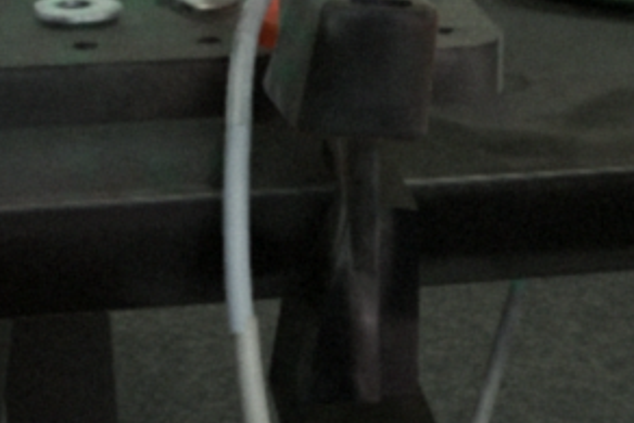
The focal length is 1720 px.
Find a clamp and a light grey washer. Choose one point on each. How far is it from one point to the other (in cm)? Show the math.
Clamp: at (339, 391), depth ≈ 31.8 cm
Light grey washer: at (98, 3), depth ≈ 37.3 cm
Offset in the image plane ≈ 10.0 cm
Depth offset = 37.3 - 31.8 = 5.5 cm
Straight-line distance = sqrt(offset in the image plane^2 + depth offset^2) = sqrt(10.0^2 + 5.5^2) = 11.4 cm
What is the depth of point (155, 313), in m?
2.129
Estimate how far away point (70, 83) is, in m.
0.344
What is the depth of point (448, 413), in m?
1.923
